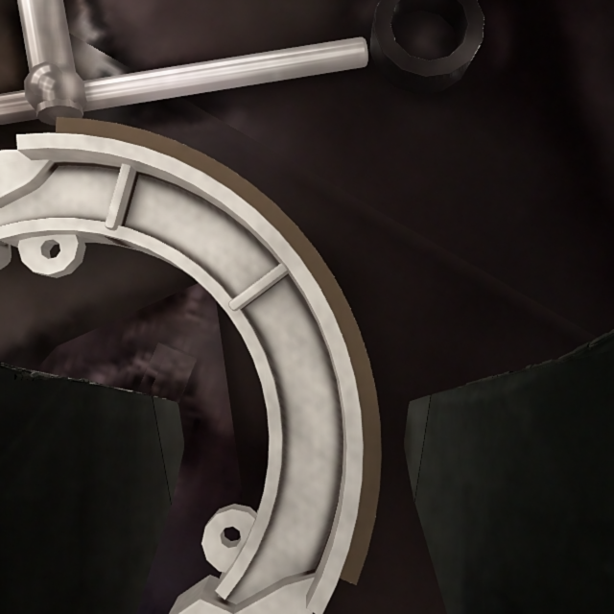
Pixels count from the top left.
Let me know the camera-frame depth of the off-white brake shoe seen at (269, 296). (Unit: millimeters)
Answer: About 120 mm
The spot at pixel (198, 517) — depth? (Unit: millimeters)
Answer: About 125 mm
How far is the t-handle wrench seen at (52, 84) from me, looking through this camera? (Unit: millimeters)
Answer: About 126 mm
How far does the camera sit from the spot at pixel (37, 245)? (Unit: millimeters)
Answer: About 121 mm
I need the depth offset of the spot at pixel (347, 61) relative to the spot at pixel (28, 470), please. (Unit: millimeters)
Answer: About 81 mm
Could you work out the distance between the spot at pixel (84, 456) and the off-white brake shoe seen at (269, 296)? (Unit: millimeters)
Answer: About 59 mm
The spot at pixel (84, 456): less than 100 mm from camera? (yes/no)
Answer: Yes
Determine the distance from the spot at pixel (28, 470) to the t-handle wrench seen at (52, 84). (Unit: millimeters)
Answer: About 101 mm
